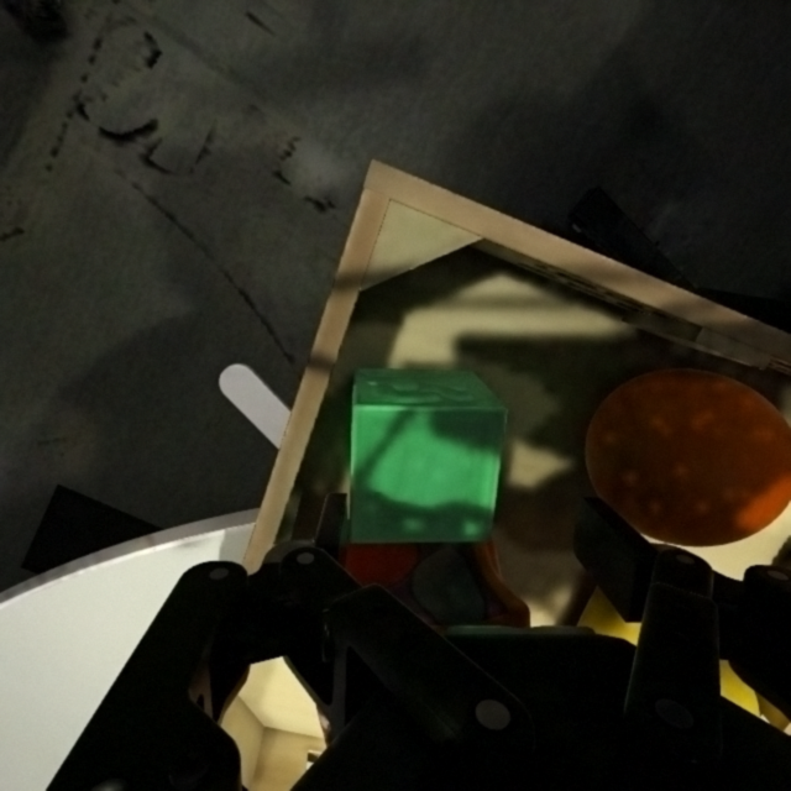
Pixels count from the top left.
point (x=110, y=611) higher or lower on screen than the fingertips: Lower.
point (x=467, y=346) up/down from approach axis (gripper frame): 0.053 m up.
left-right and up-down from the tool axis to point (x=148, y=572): 0.145 m left, 0.062 m down.
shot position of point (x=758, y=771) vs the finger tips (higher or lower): Lower.
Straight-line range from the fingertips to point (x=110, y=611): 0.199 m.
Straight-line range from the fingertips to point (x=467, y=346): 0.074 m.
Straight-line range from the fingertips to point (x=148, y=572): 0.170 m.
